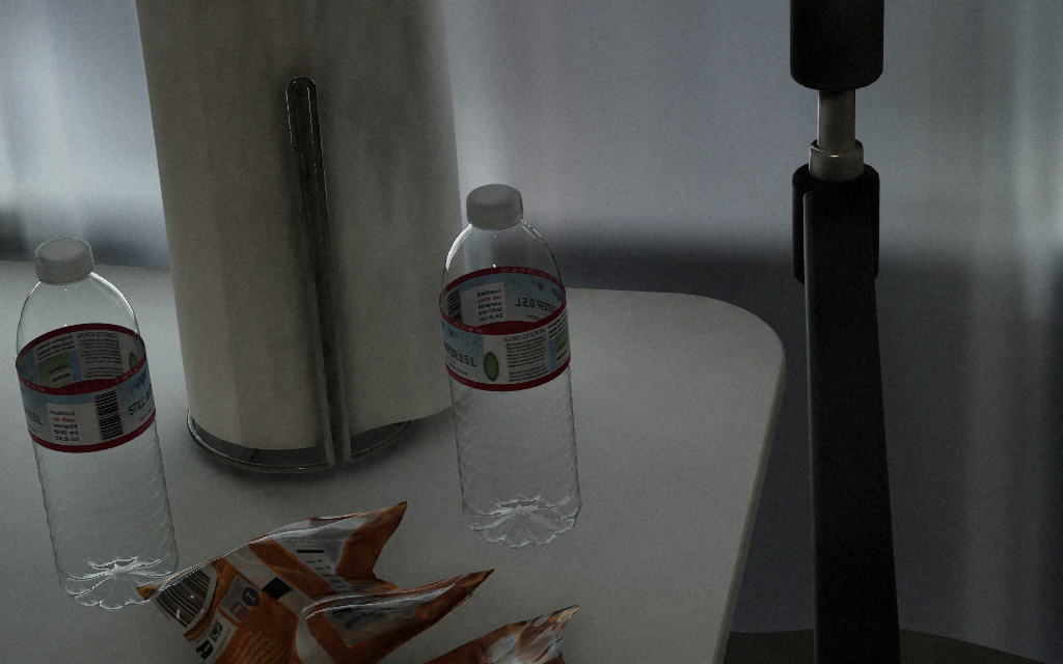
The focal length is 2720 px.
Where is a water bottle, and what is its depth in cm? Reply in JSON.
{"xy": [503, 410], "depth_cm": 137.2}
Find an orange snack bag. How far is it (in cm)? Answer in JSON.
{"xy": [304, 564], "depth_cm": 133.0}
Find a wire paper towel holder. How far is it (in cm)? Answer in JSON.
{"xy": [323, 398], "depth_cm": 146.6}
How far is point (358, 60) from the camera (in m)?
1.399
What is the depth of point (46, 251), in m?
1.322
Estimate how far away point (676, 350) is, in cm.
159.2
